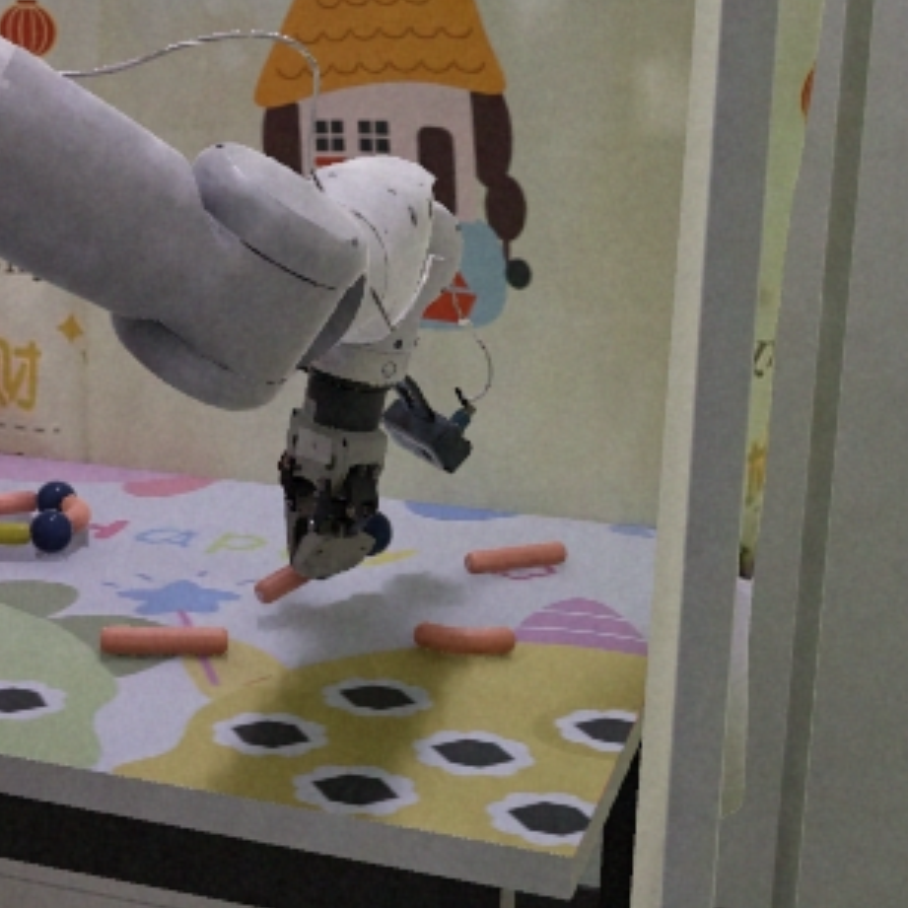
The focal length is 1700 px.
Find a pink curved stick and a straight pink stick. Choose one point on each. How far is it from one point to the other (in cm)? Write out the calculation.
Pink curved stick: at (480, 646), depth ≈ 115.7 cm
Straight pink stick: at (158, 637), depth ≈ 114.7 cm
Difference in the image plane ≈ 21.8 cm
Depth difference = 115.7 - 114.7 = 1.0 cm
Total distance = √(difference in the image plane² + depth difference²) = √(21.8² + 1.0²) = 21.8 cm
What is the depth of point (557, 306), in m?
1.48
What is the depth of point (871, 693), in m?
1.77
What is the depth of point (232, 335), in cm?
82.9
